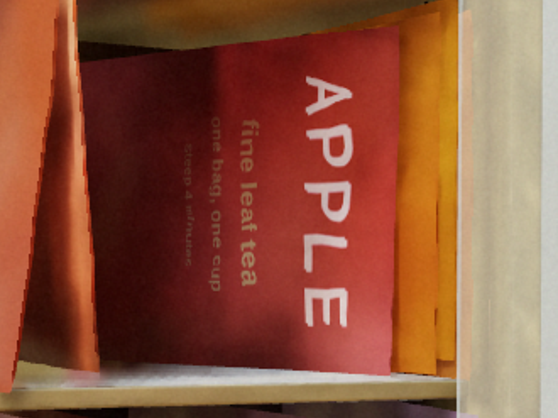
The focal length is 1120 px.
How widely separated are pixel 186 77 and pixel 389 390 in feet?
0.258

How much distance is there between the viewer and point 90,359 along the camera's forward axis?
0.169 meters

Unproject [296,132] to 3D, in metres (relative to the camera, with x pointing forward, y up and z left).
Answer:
(0.209, 0.014, -0.003)

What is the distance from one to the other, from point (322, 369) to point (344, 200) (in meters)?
0.031

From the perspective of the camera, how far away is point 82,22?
0.755ft

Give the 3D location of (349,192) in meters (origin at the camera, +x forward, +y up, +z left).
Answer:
(0.202, 0.003, -0.013)

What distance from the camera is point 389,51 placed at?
0.653 feet

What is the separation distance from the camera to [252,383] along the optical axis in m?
0.176

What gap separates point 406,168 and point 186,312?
54 millimetres

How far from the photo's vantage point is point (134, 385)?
6.75 inches

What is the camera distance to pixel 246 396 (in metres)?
0.174

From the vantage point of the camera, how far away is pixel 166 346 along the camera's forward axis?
22.5 centimetres

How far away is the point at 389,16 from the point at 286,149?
3.1 cm

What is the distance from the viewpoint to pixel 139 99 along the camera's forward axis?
0.232 m

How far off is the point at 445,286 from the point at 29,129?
73mm

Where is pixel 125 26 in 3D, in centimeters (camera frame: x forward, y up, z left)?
(23.2, 3.7, 3.1)

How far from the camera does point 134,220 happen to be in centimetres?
23.1

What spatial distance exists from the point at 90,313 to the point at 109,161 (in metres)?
0.074
